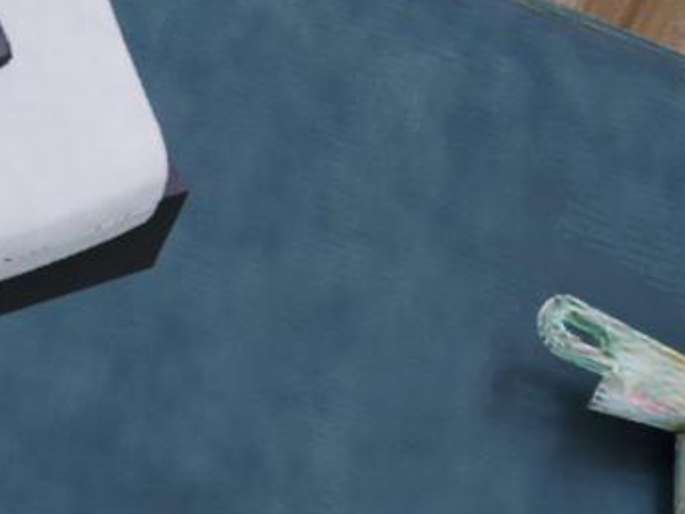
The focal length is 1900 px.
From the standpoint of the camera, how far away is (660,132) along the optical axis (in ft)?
2.643

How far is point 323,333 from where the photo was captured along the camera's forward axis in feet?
2.223

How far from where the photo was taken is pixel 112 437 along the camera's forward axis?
0.623 meters

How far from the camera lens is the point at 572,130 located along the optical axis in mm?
787

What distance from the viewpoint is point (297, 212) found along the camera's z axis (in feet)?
2.323

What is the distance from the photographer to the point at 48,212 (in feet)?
1.012

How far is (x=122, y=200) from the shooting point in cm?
31.8

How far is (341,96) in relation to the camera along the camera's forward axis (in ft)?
2.467

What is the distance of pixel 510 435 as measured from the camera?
679 millimetres
